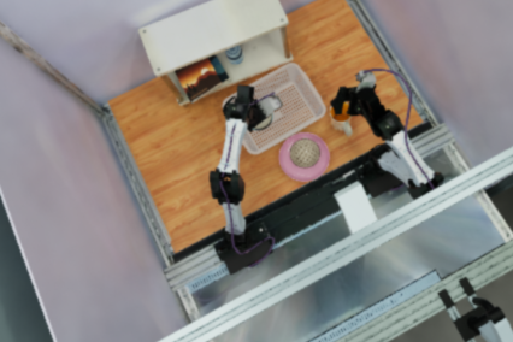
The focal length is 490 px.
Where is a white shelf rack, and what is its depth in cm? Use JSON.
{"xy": [181, 47], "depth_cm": 173.5}
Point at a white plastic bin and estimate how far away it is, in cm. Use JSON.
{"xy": [289, 68], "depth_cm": 197.5}
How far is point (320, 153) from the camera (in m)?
1.963
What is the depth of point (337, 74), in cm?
206.1
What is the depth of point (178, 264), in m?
1.870
